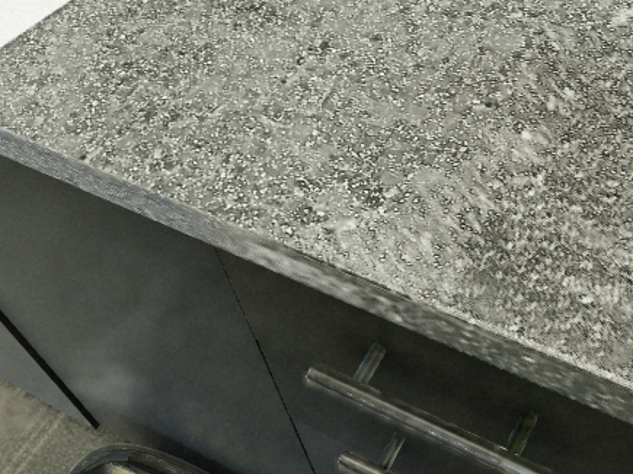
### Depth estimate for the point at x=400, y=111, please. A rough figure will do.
Depth: 51 cm.

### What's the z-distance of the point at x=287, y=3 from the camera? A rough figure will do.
Roughly 57 cm from the viewpoint.

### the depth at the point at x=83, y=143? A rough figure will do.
The point at x=83, y=143 sits about 53 cm away.

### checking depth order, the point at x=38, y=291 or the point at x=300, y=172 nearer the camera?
Should be the point at x=300, y=172.

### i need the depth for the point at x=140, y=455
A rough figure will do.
Roughly 109 cm.

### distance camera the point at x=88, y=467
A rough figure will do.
Approximately 110 cm.

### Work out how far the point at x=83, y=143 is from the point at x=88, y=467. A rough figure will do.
Just about 67 cm.

